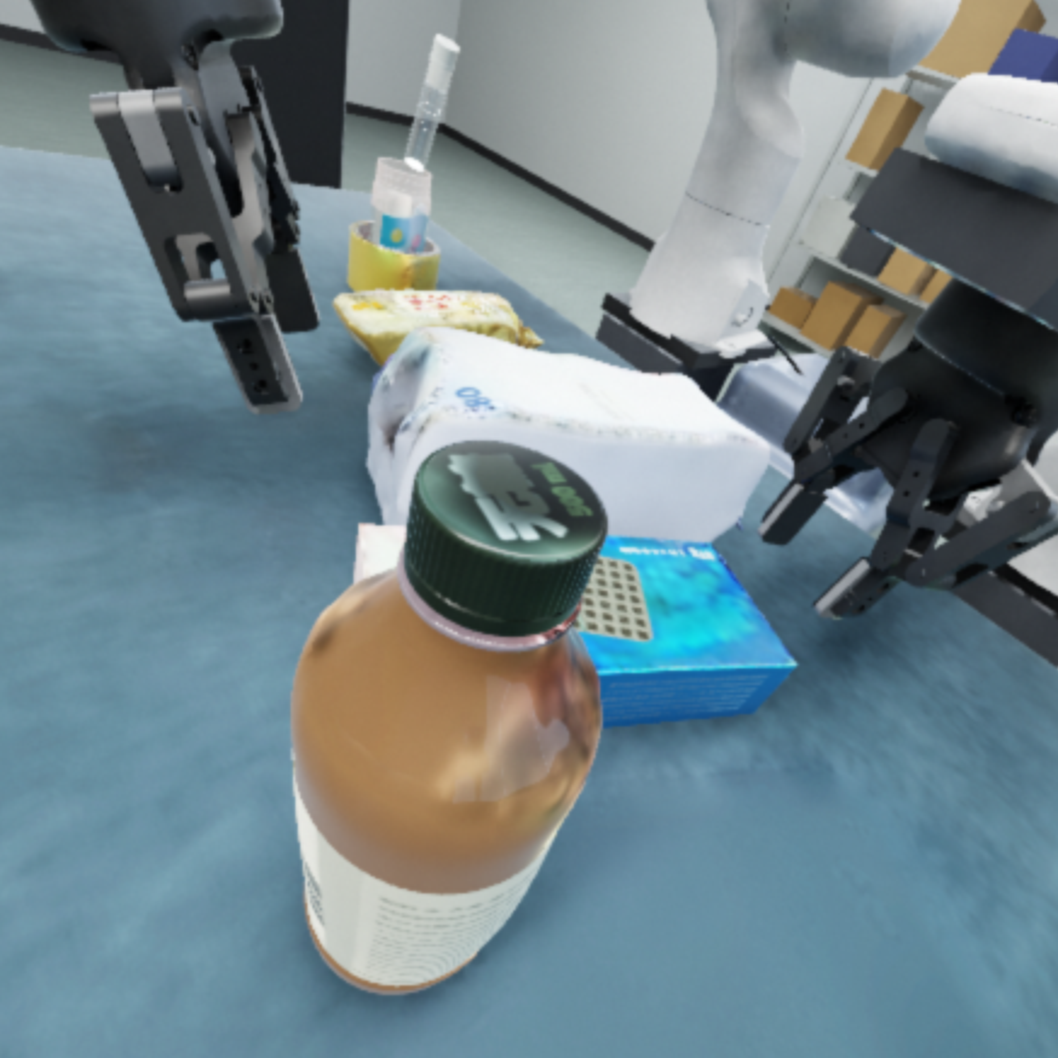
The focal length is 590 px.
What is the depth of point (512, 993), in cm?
20.7
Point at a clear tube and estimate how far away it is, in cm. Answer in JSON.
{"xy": [420, 131], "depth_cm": 52.0}
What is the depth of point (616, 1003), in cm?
21.4
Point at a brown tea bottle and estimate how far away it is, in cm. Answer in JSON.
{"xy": [427, 768], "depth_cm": 9.4}
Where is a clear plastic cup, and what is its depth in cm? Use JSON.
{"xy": [403, 226], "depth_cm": 56.9}
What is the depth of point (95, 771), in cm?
22.1
